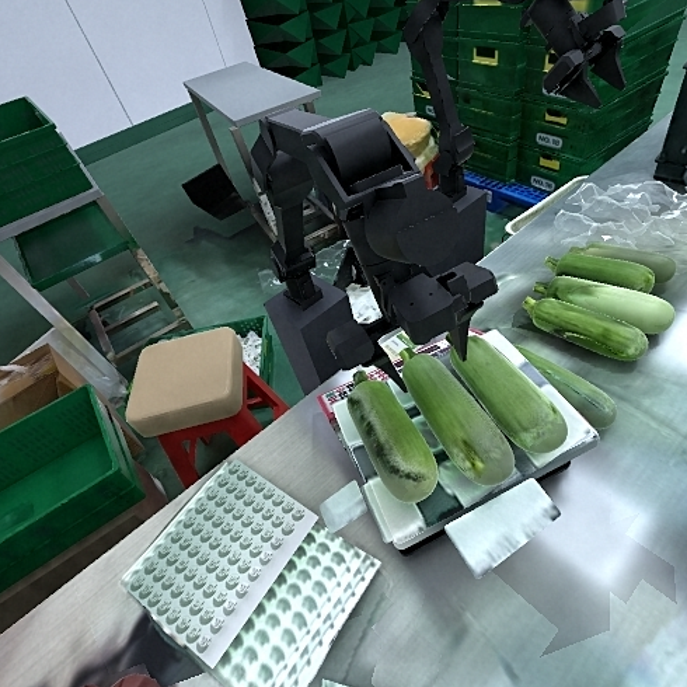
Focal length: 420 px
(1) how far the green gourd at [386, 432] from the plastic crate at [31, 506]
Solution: around 132.7 cm
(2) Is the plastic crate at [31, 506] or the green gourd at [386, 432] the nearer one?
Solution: the green gourd
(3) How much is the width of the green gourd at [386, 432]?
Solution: around 6.5 cm
